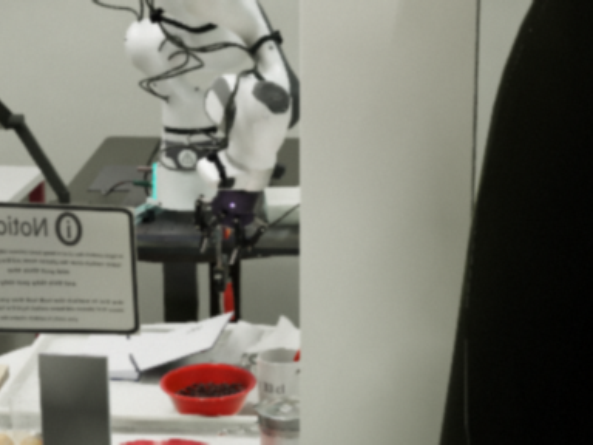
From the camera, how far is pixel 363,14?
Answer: Looks like 5.1 feet.
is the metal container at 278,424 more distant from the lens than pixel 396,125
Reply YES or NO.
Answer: YES
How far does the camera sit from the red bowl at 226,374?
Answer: Roughly 9.2 feet.
